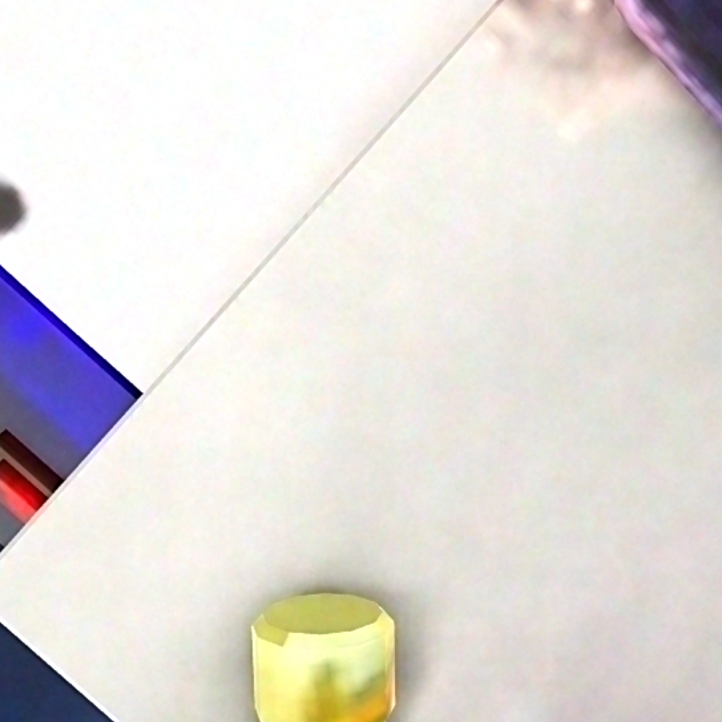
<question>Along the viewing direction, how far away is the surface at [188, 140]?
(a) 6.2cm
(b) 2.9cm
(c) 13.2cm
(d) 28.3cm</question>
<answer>c</answer>
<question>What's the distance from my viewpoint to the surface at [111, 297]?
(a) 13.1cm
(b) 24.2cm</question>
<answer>a</answer>
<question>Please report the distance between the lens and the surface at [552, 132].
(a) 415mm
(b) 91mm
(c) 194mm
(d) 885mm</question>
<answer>b</answer>
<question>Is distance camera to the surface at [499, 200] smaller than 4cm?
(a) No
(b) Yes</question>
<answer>a</answer>
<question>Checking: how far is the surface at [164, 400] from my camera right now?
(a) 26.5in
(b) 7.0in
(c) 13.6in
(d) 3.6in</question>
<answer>d</answer>
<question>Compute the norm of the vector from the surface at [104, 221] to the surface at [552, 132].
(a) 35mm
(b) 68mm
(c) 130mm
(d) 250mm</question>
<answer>b</answer>
